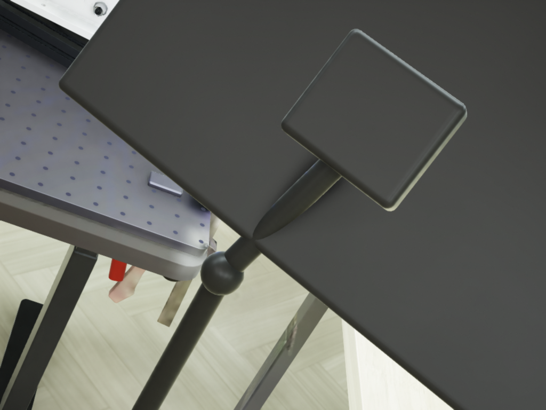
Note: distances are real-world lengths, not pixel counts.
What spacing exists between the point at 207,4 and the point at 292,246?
175mm

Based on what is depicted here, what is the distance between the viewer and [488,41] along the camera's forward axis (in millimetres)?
592

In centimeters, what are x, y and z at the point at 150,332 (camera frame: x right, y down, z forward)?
(-26.2, 27.2, 201.5)

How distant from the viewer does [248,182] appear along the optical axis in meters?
0.619

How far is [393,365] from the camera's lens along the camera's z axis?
1123 mm

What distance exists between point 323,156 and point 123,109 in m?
0.148

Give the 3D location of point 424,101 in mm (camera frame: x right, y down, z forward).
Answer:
(93, -63, 578)

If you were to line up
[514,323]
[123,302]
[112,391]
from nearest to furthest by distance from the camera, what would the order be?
1. [514,323]
2. [112,391]
3. [123,302]

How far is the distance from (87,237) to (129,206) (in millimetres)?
64

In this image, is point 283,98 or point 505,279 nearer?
point 505,279

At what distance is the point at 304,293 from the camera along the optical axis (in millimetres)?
2362

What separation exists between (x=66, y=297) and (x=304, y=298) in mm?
996

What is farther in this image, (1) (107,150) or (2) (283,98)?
(1) (107,150)

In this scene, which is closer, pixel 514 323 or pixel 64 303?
pixel 514 323

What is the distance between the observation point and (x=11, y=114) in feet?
3.434

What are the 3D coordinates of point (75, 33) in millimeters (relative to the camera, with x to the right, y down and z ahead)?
(-247, -215, 1182)

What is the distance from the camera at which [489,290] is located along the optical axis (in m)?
0.576

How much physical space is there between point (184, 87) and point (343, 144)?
122 millimetres

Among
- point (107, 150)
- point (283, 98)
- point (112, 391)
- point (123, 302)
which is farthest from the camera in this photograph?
point (123, 302)

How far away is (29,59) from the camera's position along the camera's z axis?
114.9 cm

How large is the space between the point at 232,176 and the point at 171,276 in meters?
0.405

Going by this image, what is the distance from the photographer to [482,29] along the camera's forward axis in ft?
1.949

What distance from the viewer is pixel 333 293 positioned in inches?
23.53
